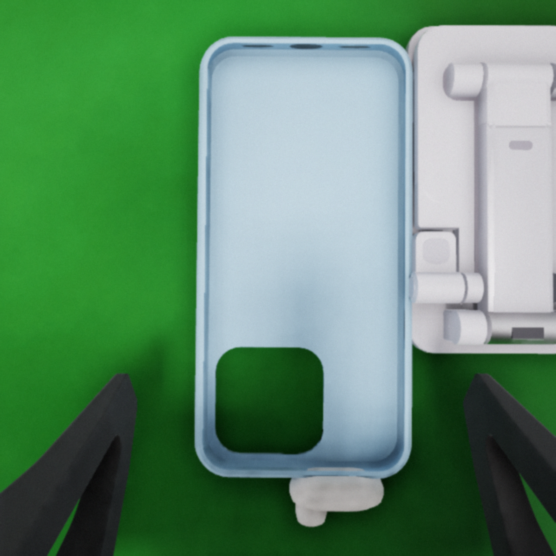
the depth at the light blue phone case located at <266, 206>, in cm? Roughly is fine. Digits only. 17
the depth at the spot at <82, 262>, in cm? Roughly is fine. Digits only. 17
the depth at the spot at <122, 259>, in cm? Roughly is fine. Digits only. 17
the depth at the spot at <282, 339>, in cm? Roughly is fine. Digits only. 17
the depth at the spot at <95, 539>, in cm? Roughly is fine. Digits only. 11
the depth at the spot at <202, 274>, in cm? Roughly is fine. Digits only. 16
